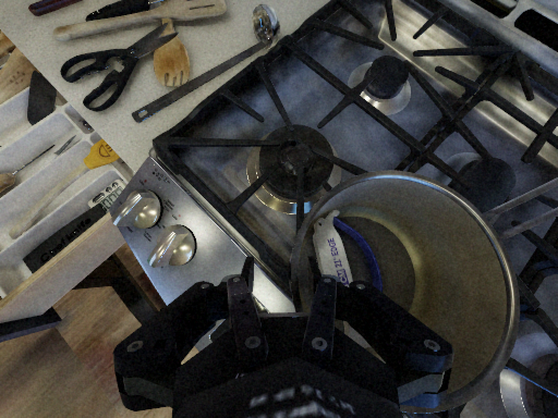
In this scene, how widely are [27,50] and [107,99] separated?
177 millimetres

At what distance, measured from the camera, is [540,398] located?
0.281 metres

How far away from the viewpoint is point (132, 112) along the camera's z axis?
365 mm

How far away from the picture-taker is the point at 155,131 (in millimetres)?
358

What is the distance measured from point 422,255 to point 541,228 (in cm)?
28.4

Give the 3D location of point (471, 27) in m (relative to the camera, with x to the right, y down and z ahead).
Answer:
(0.316, -0.298, 0.375)

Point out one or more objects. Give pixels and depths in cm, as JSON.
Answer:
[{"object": "black stove grate", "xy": [487, 41], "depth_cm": 37.4}, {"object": "wooden slotted spoon", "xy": [164, 59], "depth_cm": 38.5}, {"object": "ladle", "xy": [263, 15], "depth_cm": 38.6}, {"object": "drawer", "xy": [21, 311], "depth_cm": 39.1}, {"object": "slotted wooden turner", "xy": [216, 9], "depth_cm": 40.0}, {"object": "knife sharpener", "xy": [328, 238], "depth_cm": 25.5}]

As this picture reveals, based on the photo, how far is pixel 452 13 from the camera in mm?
379

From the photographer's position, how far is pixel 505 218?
37.3cm

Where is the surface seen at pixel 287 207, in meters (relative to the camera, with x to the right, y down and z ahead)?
(0.013, -0.003, 0.358)

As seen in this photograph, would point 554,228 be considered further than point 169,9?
No

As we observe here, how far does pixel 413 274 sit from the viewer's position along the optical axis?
26.4 centimetres

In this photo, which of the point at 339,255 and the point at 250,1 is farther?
the point at 250,1

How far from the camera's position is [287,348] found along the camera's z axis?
95 mm

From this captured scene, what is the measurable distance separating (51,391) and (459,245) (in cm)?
164.4

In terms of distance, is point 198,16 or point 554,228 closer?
point 554,228

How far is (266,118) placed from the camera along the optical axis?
387 mm

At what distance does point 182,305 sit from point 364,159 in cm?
36.2
